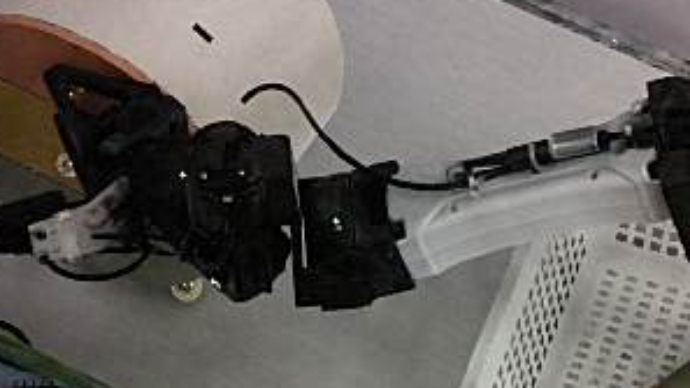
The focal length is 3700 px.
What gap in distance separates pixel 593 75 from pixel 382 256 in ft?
1.58

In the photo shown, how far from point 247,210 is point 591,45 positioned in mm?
564

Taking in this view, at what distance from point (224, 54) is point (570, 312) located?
34.3cm

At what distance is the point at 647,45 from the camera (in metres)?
2.87

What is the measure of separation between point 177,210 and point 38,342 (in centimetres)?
28.0

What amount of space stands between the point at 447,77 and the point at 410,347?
256 mm

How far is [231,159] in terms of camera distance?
2354 millimetres

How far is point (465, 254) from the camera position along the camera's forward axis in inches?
95.04

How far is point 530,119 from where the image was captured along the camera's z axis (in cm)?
280.0

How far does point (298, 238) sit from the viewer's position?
93.95 inches

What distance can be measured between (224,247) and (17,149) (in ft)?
1.09

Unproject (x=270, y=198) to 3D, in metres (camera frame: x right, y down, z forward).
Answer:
(-0.047, 0.003, 2.365)

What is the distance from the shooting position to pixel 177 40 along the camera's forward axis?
251.2cm

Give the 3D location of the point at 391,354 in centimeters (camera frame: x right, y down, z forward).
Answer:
(3.3, 11.5, 266.2)

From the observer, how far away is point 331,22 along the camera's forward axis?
2.60 m

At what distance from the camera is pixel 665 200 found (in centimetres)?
235.0

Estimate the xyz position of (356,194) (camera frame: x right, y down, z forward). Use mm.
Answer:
(8, 0, 2418)

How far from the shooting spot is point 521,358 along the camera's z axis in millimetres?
2595
